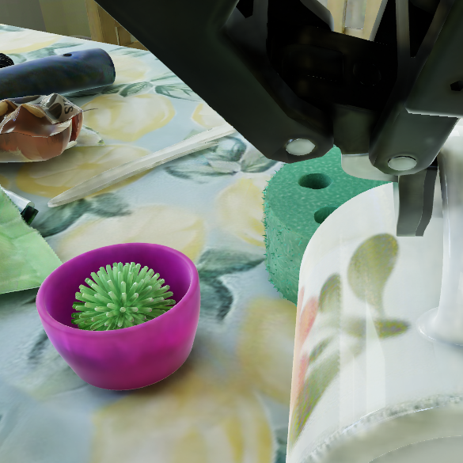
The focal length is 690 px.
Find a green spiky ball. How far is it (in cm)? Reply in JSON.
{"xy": [136, 301], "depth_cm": 25.9}
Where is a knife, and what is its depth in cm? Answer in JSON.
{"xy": [129, 166], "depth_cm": 40.5}
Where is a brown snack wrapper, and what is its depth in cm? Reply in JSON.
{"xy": [5, 135], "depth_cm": 38.4}
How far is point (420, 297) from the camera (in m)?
0.169
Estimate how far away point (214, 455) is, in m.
0.233
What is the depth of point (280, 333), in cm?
28.6
